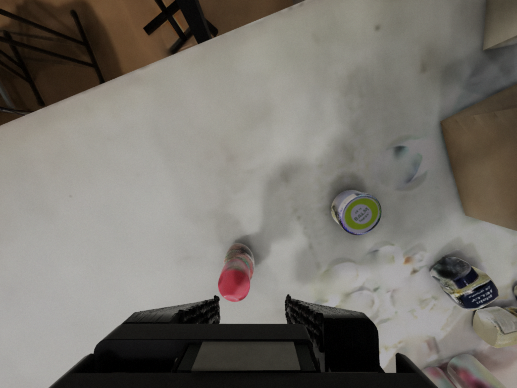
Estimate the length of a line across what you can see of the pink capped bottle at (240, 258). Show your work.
Physical size ≈ 3.2 cm
Endpoints: (226, 251), (254, 266)
Size in the image = √((254 − 226)² + (266 − 251)²) = 32 px
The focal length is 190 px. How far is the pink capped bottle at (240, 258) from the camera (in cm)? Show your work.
Depth = focal length × physical size / size in the image = 190 × 3.2 / 32 = 19.0 cm
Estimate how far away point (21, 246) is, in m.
0.21
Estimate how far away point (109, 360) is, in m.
0.06
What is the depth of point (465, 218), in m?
0.21
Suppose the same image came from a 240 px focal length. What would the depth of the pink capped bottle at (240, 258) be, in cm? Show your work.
Depth = focal length × physical size / size in the image = 240 × 3.2 / 32 = 24.0 cm
